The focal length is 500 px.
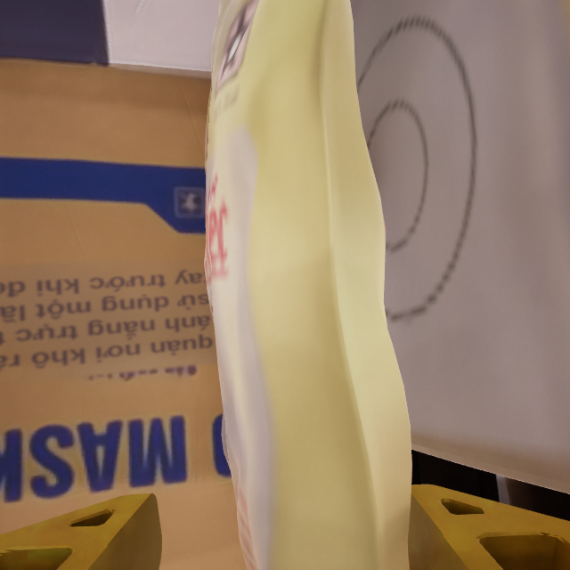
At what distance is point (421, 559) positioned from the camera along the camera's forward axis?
0.079 metres

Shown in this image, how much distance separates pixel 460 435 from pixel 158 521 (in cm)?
6.9

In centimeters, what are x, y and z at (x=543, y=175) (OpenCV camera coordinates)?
(4.6, -2.0, 8.9)

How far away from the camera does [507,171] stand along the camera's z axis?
98 mm

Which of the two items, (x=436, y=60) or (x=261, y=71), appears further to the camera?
(x=436, y=60)

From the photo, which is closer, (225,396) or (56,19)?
(225,396)

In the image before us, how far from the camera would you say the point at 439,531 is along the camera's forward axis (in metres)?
0.070

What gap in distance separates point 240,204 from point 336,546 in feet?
0.186

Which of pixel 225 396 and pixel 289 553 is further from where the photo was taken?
pixel 225 396

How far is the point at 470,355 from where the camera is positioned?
0.111 m

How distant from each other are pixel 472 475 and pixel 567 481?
2.230ft

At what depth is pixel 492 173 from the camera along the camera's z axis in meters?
0.102

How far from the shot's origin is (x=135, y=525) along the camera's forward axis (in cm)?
8.0

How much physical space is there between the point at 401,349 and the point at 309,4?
0.318 feet

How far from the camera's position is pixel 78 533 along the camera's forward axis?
0.240ft

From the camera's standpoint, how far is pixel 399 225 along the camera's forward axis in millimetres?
143

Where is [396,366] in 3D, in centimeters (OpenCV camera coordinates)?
(1.7, 1.3, 7.8)
